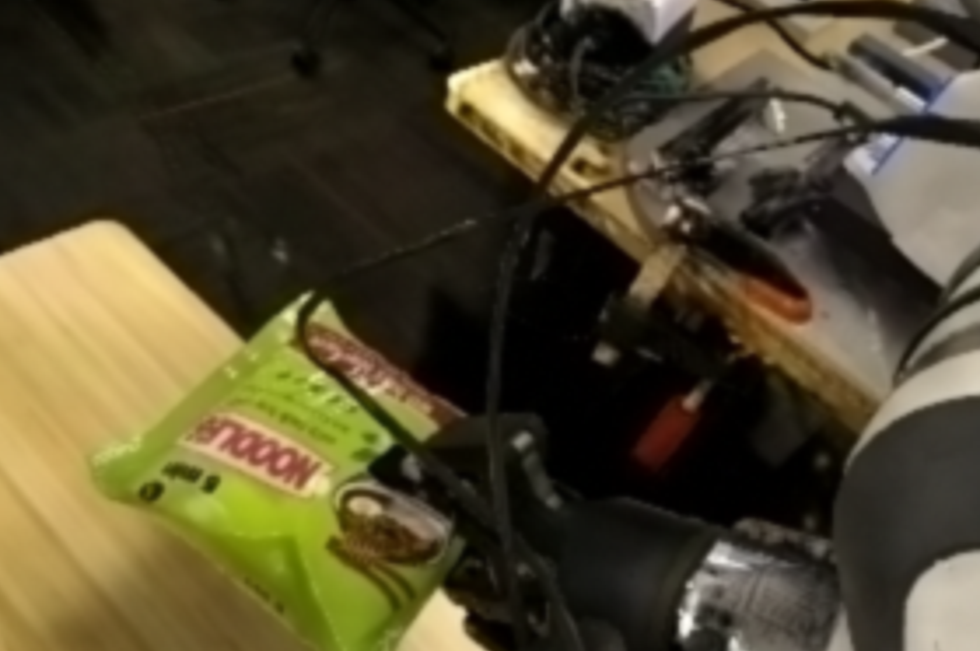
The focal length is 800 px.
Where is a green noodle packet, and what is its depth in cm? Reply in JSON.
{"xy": [267, 516], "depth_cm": 36.4}
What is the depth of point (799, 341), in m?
0.47
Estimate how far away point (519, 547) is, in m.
0.24
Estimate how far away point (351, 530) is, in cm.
36.5
